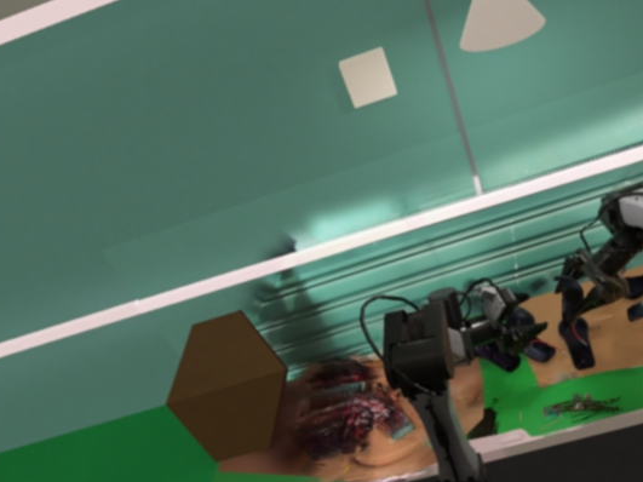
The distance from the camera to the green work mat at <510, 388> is 1.3 m.
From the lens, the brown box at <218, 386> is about 1.3 m away.
